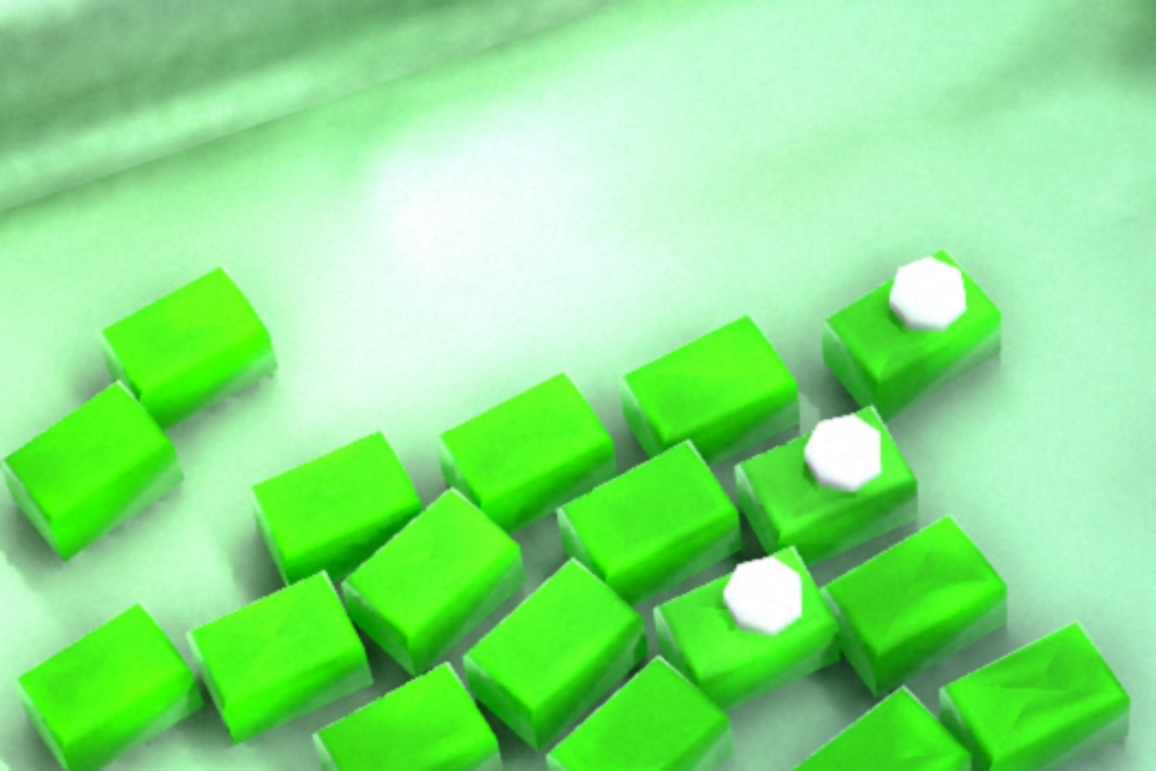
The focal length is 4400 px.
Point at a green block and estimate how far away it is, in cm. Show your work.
Position in the image: (645, 512)
Endpoints: (621, 474), (678, 582)
Apparent size = sqrt((678 - 621)^2 + (582 - 474)^2) = 122 px
Real size ≈ 1.2 cm
Depth = focal length * real size / apparent size = 4400 * 1.2 / 122 = 43.3 cm
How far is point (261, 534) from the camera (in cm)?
41.4
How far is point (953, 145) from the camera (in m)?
0.425
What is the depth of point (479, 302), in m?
0.424
